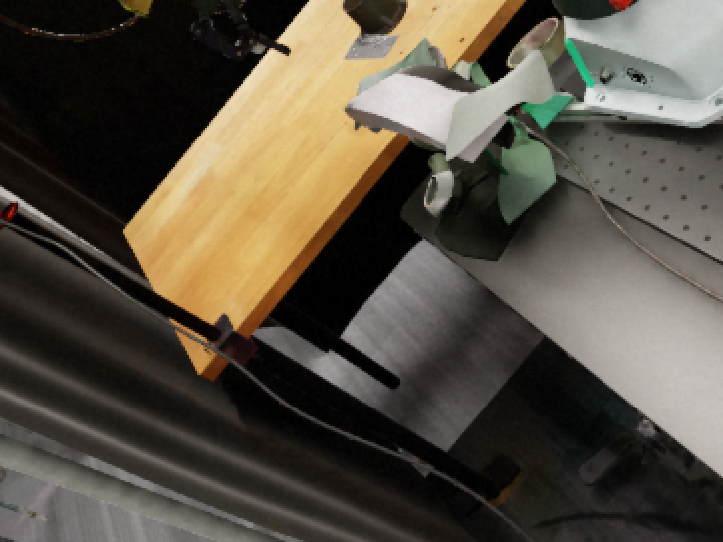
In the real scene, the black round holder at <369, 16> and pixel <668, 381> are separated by eighty-four centimetres, point to point.
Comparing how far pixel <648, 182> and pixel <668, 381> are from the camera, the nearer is pixel <668, 381>.
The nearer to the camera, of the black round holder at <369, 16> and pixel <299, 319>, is the black round holder at <369, 16>.
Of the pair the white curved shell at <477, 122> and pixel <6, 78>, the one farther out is pixel <6, 78>.
